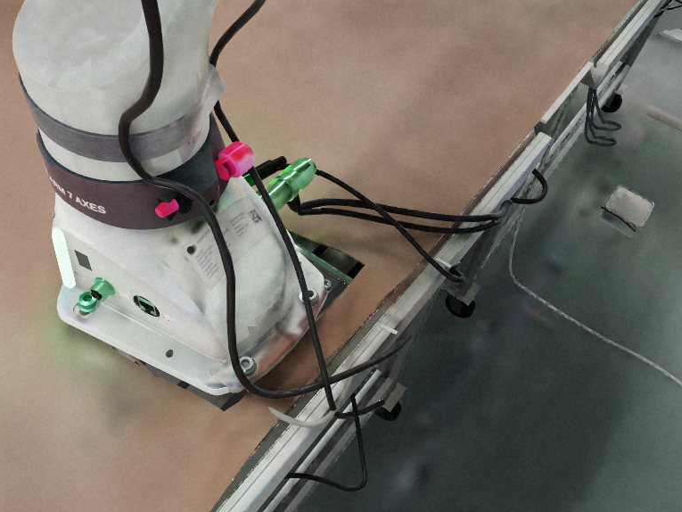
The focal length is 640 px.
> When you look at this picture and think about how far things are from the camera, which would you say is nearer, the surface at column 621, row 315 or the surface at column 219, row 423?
the surface at column 219, row 423
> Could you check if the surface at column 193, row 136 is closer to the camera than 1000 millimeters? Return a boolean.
true
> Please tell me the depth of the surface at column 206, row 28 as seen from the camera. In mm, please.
366 millimeters
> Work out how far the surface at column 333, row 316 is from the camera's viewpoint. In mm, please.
538 millimeters
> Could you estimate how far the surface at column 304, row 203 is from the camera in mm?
579 millimeters
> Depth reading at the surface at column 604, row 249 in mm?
1679 millimeters
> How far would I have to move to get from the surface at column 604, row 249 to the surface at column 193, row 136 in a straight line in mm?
1497 millimeters
